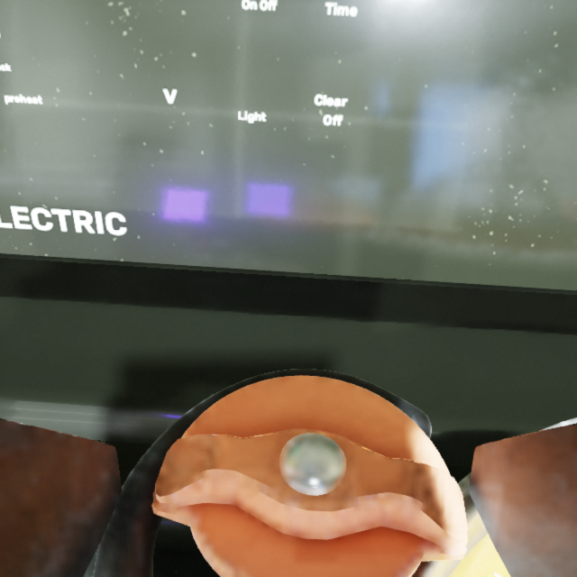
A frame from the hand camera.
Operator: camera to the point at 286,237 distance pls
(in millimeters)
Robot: 167 mm
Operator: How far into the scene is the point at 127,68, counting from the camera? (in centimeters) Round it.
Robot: 15 cm
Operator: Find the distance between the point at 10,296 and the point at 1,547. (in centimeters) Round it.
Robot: 20 cm
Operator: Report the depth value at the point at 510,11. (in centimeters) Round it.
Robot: 14 cm
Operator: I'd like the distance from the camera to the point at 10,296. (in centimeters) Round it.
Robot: 24 cm
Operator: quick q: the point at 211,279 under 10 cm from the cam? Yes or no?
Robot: no
